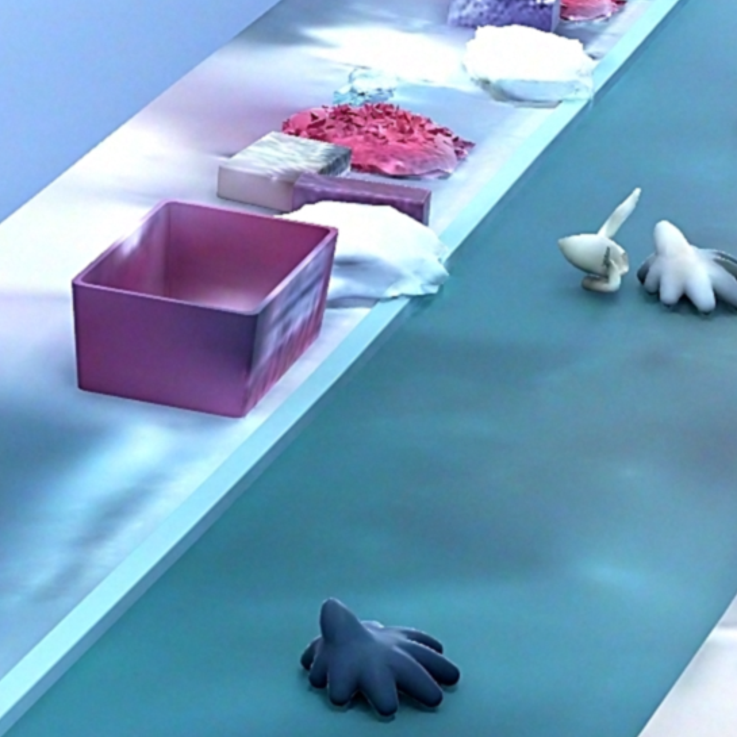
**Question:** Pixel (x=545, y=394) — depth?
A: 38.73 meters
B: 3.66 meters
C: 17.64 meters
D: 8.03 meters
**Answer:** B

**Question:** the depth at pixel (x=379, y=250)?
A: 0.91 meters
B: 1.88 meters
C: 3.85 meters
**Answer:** C

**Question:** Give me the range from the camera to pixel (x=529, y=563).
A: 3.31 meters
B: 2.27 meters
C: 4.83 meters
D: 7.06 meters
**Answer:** A

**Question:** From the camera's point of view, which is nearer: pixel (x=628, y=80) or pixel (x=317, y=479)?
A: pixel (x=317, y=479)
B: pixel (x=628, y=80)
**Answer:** A

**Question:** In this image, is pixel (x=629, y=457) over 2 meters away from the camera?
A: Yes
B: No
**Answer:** A

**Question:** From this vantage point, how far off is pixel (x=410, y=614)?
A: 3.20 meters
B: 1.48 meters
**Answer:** A

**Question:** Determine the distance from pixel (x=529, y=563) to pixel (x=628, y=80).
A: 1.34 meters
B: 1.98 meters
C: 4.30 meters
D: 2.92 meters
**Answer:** A

